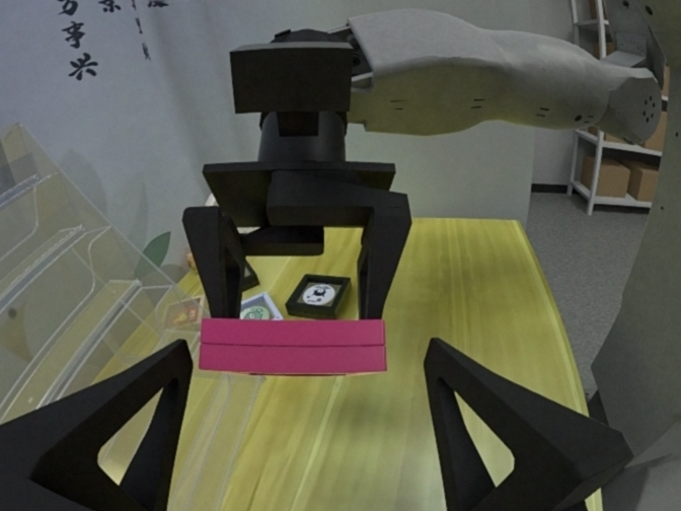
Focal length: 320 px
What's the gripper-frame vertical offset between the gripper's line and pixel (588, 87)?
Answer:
Target offset 0.139 metres up.
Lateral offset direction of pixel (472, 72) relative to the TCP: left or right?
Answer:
Easy: right.
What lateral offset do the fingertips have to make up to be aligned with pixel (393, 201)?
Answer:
Close to 0.041 metres to the right.
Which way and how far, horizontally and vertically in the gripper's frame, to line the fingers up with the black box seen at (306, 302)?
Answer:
Go 0.015 metres to the left and 0.152 metres down.
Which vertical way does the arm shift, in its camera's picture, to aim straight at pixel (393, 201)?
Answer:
The answer is up.
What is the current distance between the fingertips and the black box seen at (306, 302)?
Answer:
approx 0.295 metres
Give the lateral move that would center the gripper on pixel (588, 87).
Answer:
0.263 metres to the right, approximately.
